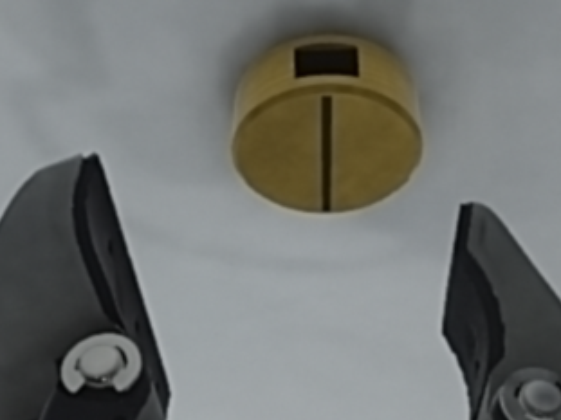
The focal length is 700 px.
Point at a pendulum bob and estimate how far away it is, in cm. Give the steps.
Position in the image: (309, 91)
Edge pixels: (232, 124), (419, 124)
Size in pixels = 419 - 232 = 187 px
True size ≈ 3.7 cm
Depth = focal length × true size / size in pixels = 700 × 3.7 / 187 = 13.9 cm
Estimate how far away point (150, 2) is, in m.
0.134
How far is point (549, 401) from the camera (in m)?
0.080
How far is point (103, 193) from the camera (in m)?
0.097
